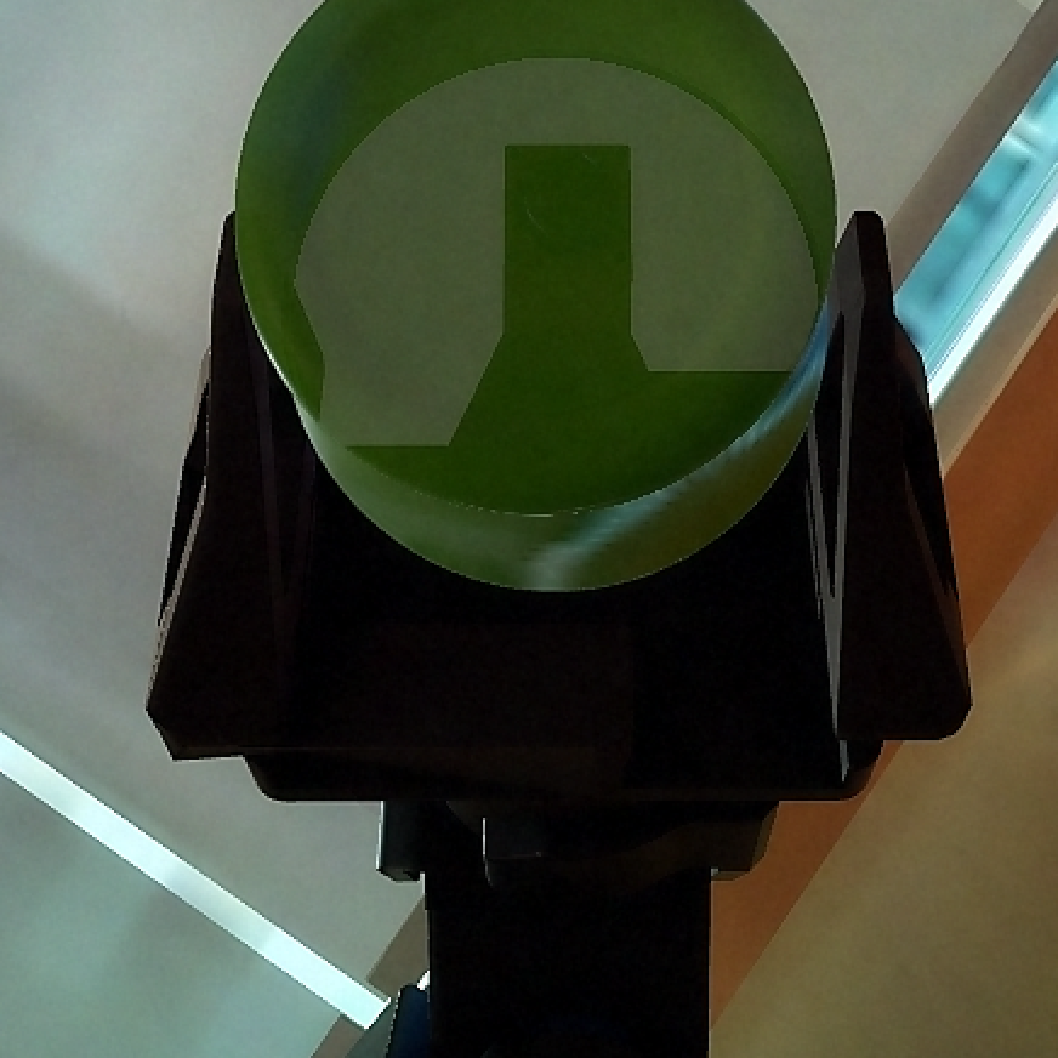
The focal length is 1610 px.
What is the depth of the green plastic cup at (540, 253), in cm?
14.6
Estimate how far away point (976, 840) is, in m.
0.704
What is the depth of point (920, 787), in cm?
82.9
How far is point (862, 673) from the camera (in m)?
0.229
